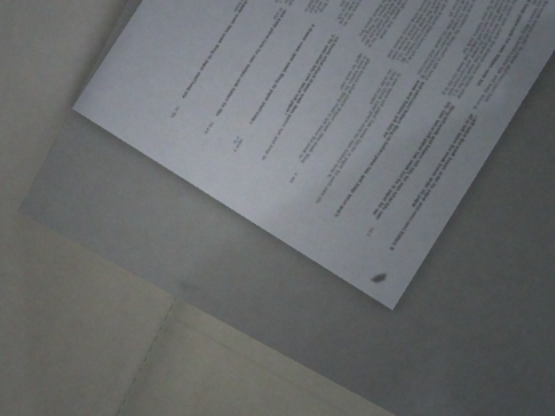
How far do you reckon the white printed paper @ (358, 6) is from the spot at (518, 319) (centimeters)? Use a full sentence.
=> The straight-line distance between the white printed paper @ (358, 6) and the spot at (518, 319) is 18.4 centimetres.
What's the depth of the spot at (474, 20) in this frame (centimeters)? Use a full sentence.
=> The spot at (474, 20) has a depth from the camera of 26.4 centimetres.
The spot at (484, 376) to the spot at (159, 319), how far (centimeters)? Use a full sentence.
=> The direct distance between the spot at (484, 376) and the spot at (159, 319) works out to 68.1 centimetres.
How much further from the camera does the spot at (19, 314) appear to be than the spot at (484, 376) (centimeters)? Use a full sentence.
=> Relative to the camera, the spot at (19, 314) is deeper than the spot at (484, 376) by 7.1 centimetres.
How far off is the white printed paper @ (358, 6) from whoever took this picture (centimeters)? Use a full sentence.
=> Relative to the camera, the white printed paper @ (358, 6) sits at a depth of 26.5 centimetres.
